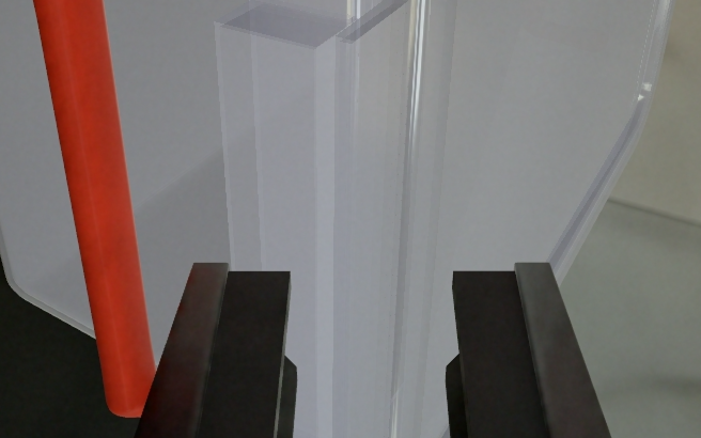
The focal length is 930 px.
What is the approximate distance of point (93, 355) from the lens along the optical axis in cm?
23.6

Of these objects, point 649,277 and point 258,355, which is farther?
point 649,277

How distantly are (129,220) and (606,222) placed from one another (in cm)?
35.8

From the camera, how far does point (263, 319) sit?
0.346 ft

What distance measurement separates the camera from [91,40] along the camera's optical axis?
0.122 meters

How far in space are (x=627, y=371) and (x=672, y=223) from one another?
0.076 m

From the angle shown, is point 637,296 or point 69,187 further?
point 637,296

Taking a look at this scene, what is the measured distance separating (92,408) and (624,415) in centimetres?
29.7

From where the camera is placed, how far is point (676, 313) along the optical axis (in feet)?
1.463

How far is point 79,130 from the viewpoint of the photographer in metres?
0.125

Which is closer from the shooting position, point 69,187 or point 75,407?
point 69,187

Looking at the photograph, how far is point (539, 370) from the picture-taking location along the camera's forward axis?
98 mm

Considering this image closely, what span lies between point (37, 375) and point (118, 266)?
9.3cm

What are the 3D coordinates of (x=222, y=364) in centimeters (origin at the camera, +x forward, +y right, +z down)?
(10.0, -1.4, 1.6)

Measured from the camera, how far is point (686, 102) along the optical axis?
446 millimetres

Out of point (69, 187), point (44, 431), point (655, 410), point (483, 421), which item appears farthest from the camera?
point (655, 410)

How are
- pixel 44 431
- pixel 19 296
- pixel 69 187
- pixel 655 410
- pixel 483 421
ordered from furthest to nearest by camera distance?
pixel 655 410 > pixel 44 431 > pixel 19 296 > pixel 69 187 > pixel 483 421

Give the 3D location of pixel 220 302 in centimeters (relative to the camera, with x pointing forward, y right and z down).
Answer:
(10.7, -1.5, 1.0)

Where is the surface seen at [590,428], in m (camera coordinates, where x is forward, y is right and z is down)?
(0.091, 0.024, 0.021)

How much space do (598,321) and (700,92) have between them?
0.121 m

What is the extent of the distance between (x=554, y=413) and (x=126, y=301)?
7.6 centimetres

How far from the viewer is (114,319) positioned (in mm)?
144

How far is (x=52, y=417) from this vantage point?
0.750 feet
